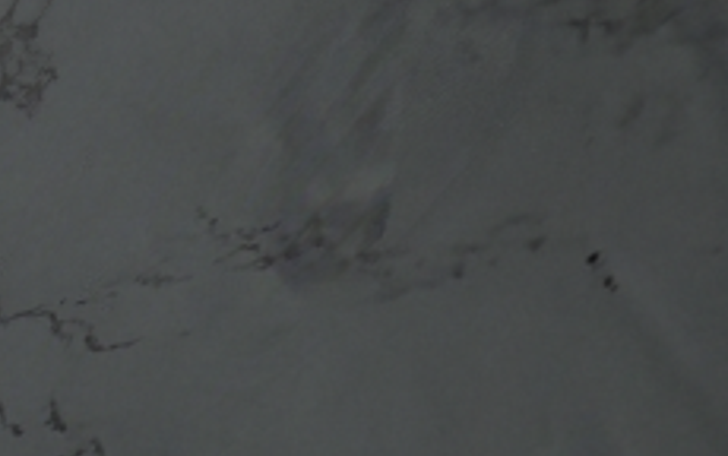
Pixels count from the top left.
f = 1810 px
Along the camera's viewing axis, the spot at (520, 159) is 12 in out.
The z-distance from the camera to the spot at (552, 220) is 11 in.
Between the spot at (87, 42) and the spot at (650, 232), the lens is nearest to the spot at (650, 232).
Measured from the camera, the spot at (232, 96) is 14 in away.
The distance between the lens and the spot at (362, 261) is 12 in.
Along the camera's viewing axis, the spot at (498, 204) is 12 in out.
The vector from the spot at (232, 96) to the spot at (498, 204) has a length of 3 in.
